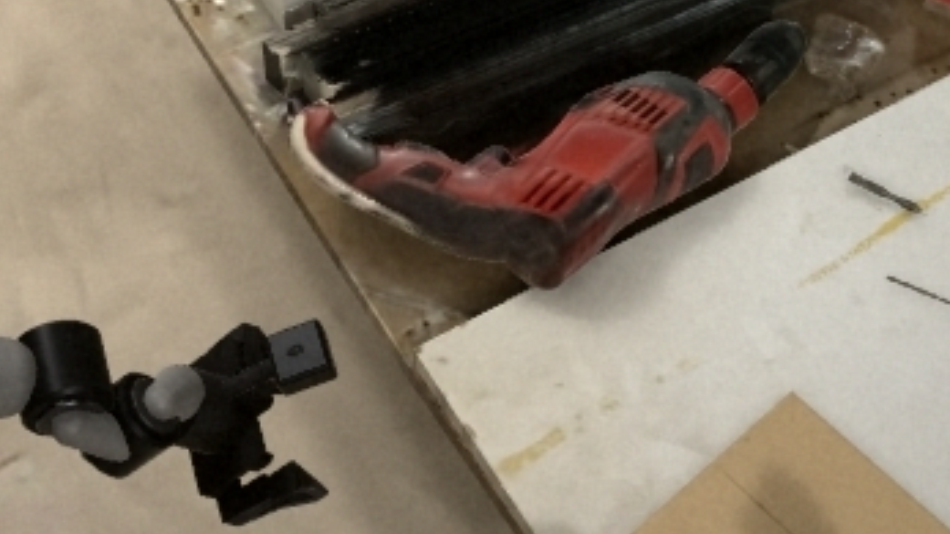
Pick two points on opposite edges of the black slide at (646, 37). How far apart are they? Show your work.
Actual size ≈ 4.0 cm
Edges: (634, 8), (655, 59)
Apparent size = sqrt((655 - 634)^2 + (59 - 8)^2) = 55 px
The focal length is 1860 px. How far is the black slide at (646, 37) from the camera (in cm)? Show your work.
Depth = focal length * actual size / apparent size = 1860 * 4.0 / 55 = 135.3 cm
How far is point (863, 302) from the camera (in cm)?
115.6
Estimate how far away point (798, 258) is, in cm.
117.8
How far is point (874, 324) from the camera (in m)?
1.15
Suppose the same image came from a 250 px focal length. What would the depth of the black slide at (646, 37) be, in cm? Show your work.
Depth = focal length * actual size / apparent size = 250 * 4.0 / 55 = 18.2 cm
